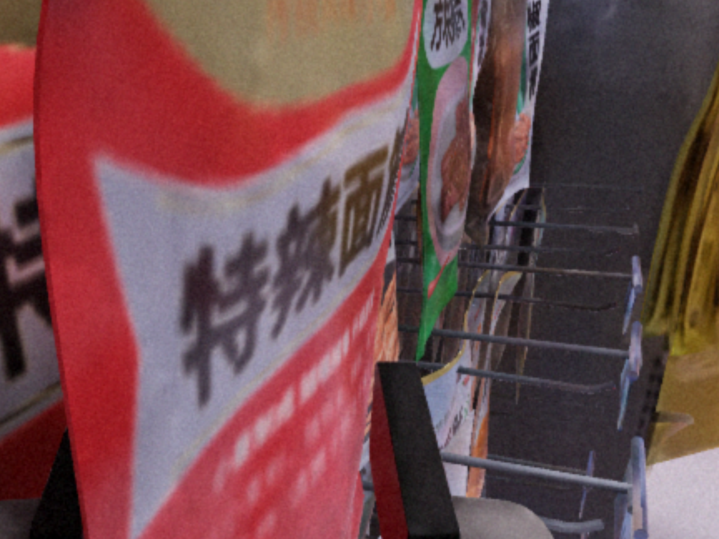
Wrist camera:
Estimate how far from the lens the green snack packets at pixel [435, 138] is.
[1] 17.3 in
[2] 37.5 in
[1]
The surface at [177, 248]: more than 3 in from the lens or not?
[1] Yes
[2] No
[1]
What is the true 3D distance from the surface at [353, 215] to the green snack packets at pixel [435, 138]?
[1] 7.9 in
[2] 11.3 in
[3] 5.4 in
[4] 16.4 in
[2]
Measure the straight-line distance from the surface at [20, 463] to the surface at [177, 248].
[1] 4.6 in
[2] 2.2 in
[2]
